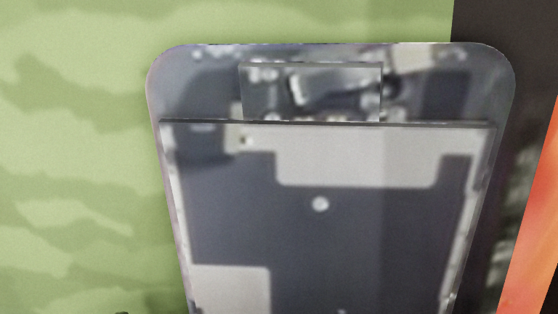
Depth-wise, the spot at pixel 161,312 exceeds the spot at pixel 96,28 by four centimetres.
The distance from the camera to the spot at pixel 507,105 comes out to seven centimetres.
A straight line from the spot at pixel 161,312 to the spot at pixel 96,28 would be seven centimetres long.
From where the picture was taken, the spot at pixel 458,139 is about seven centimetres away.
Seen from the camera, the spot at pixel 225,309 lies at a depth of ten centimetres.
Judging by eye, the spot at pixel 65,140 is eight centimetres from the camera.
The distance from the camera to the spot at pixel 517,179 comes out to eight centimetres.
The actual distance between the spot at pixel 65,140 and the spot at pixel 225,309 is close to five centimetres.
